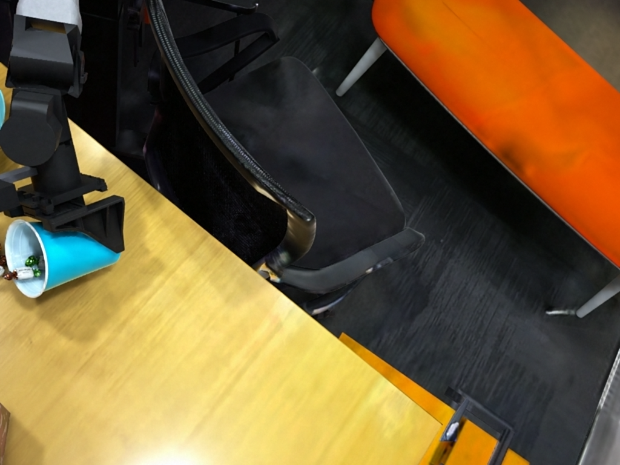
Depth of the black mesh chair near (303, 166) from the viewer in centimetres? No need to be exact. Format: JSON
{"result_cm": 143}
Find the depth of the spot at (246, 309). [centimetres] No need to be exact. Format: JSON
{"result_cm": 101}
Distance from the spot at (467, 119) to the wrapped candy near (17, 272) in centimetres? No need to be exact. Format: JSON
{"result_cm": 122}
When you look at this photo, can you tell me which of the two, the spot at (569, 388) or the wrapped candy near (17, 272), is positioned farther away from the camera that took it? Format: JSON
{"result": "spot at (569, 388)"}
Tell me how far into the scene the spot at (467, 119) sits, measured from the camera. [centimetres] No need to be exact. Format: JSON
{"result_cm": 174}
